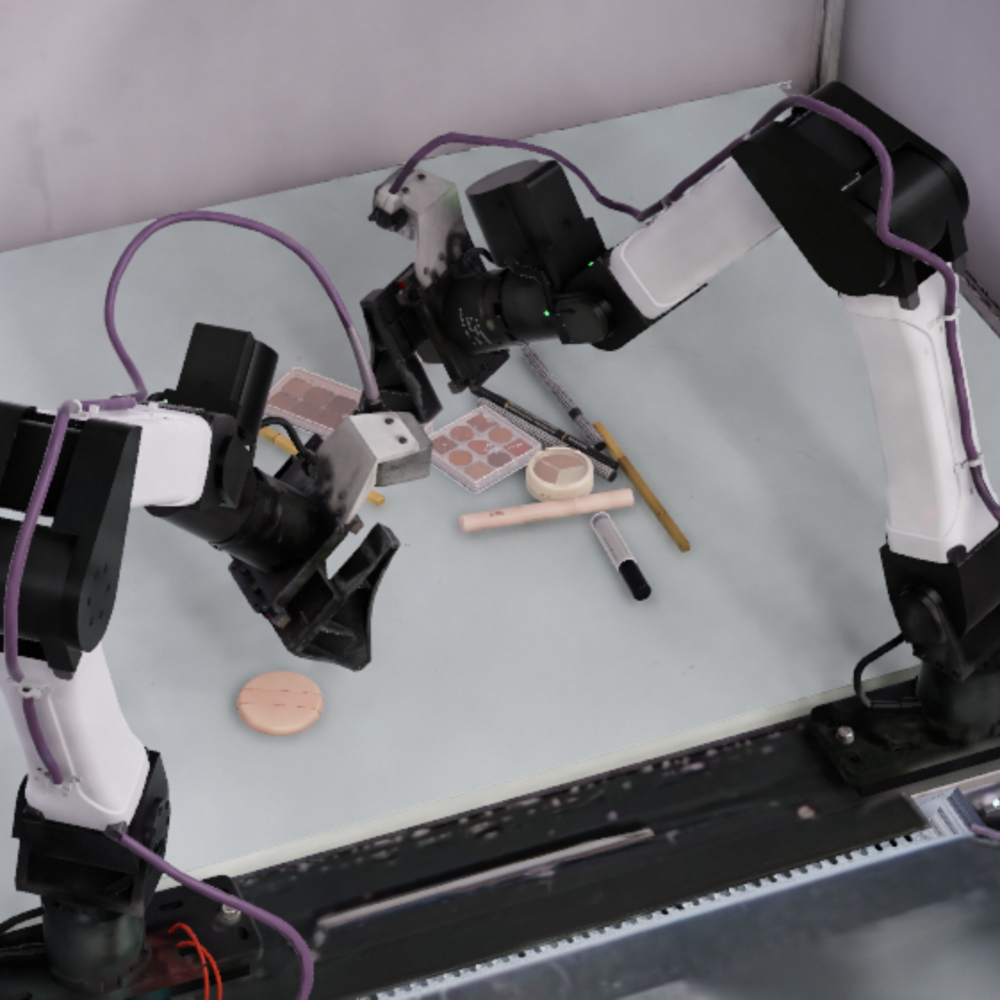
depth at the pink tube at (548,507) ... 2.37 m
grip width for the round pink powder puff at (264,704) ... 0.06 m
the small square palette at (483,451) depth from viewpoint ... 2.42 m
